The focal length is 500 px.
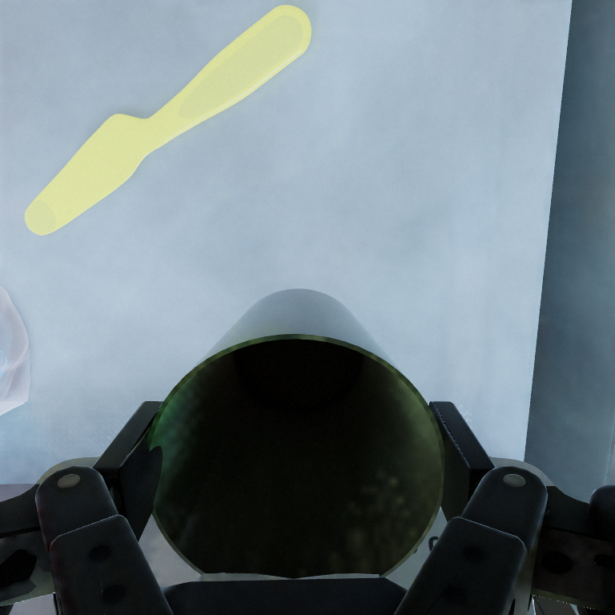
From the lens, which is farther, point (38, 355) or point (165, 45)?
point (38, 355)

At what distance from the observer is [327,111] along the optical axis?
244 millimetres

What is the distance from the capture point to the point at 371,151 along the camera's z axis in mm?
249

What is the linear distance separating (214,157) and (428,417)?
0.178 m

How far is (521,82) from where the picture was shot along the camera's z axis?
239 millimetres

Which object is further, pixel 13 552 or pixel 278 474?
pixel 278 474

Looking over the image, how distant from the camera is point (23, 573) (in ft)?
0.315

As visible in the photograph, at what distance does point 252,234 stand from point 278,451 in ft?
0.372

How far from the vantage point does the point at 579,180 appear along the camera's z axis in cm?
34.8

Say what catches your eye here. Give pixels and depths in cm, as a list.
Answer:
- yellow utensil [229,84]: 23.6 cm
- cup [338,432]: 20.3 cm

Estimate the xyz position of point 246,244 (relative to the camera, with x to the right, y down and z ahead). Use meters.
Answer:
(-0.032, -0.032, 0.260)

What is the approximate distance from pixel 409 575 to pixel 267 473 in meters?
0.120

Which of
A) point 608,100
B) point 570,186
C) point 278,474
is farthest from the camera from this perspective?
point 570,186

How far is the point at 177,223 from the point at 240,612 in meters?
0.212

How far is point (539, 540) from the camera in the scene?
0.095 meters

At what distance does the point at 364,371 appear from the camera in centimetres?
21.4

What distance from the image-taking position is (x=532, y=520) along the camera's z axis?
8.8 cm

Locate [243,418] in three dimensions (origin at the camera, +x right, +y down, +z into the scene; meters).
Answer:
(-0.026, 0.045, 0.204)
